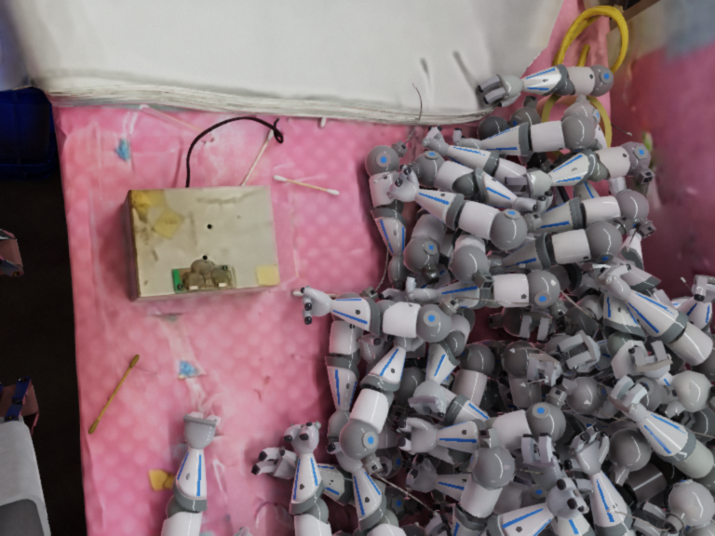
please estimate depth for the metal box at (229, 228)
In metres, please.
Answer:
0.669
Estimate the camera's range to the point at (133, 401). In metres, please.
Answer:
0.674
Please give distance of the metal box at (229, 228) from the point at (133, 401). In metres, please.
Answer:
0.175
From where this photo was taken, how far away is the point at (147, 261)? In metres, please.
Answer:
0.640
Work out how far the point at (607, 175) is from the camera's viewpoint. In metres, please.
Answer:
0.753
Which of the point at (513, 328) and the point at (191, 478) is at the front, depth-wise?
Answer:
point at (191, 478)
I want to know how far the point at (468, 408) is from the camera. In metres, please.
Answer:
0.688
